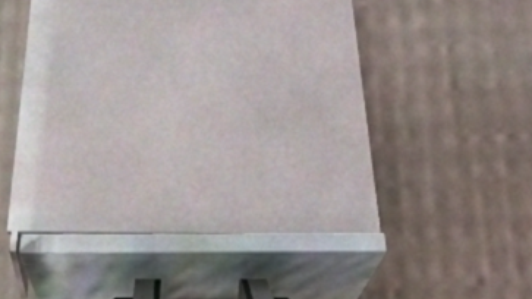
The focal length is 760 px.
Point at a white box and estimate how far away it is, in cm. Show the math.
Pixel: (241, 37)
Opposite edges: (22, 89), (361, 89)
Size in the image = 361 − 22 = 339 px
True size ≈ 9.4 cm
Distance = focal length × true size / size in the image = 760 × 9.4 / 339 = 21.1 cm
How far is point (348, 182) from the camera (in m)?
0.200
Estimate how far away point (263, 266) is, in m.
0.197
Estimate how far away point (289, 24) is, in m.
0.220
